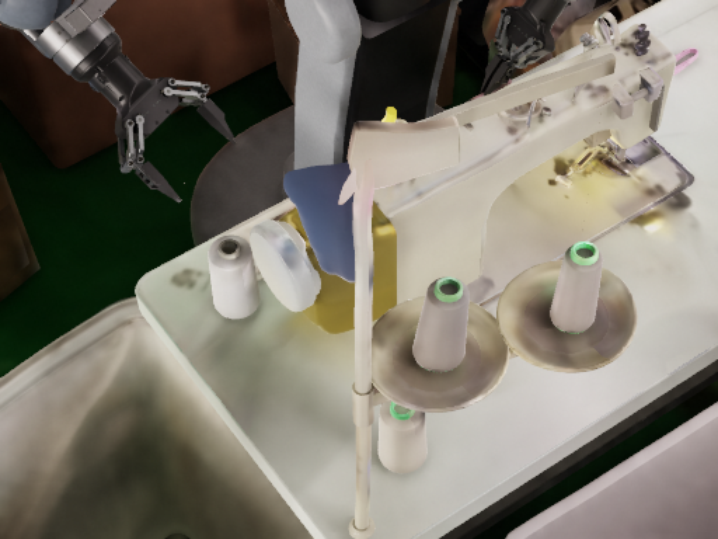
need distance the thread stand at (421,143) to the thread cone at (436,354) 1.0 feet
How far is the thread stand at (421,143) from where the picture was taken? 4.1 feet
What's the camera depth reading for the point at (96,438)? 7.4 feet
